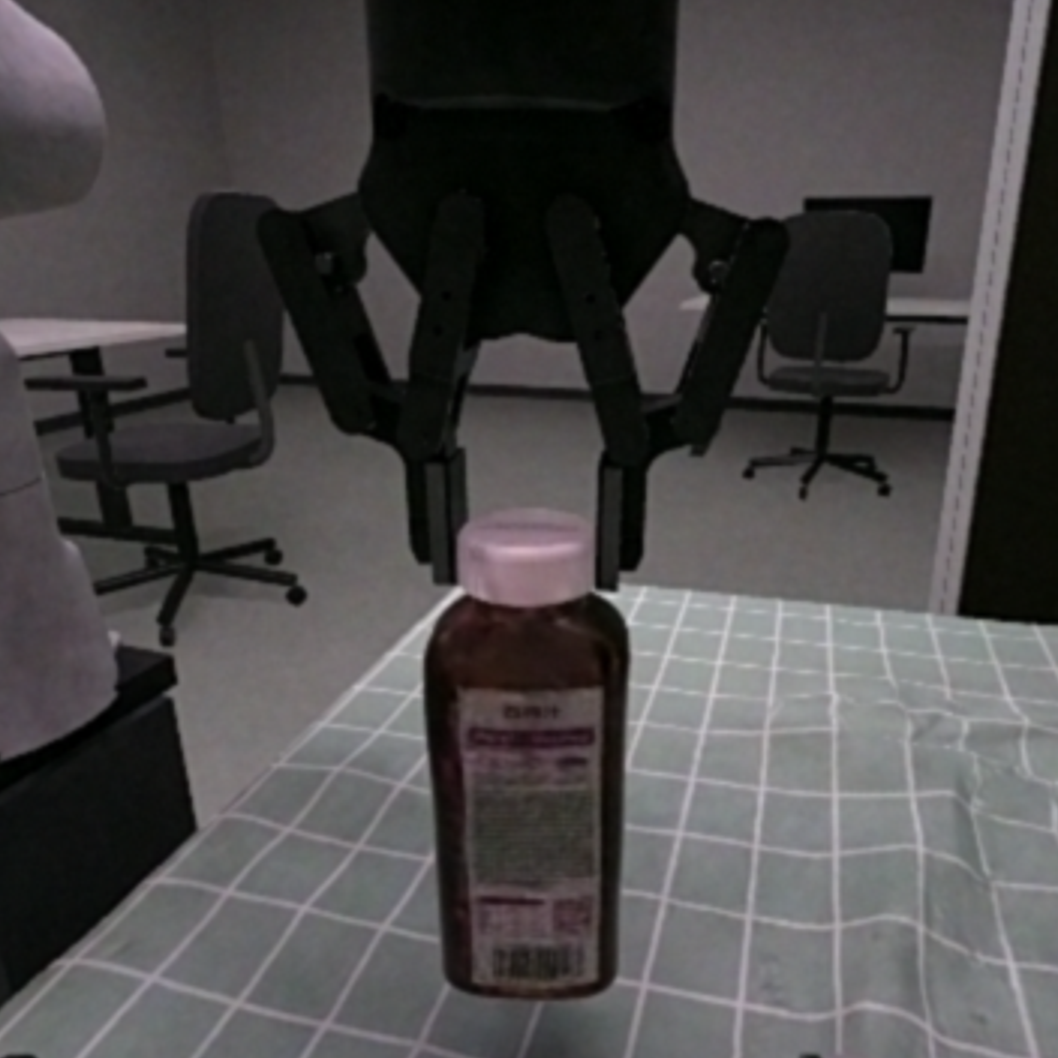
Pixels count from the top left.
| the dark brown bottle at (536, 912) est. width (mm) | 59 |
